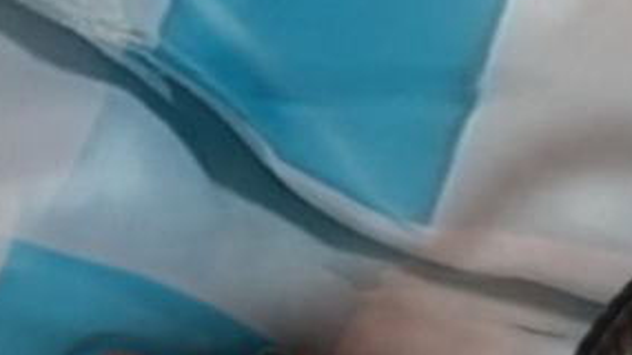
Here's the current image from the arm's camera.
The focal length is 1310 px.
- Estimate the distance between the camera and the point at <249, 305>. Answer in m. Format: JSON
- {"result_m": 0.225}
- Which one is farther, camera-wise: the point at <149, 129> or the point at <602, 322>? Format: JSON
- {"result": "point at <149, 129>"}
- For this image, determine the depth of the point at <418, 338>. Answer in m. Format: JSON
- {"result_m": 0.228}
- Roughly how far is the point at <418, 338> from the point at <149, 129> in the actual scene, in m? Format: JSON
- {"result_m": 0.059}
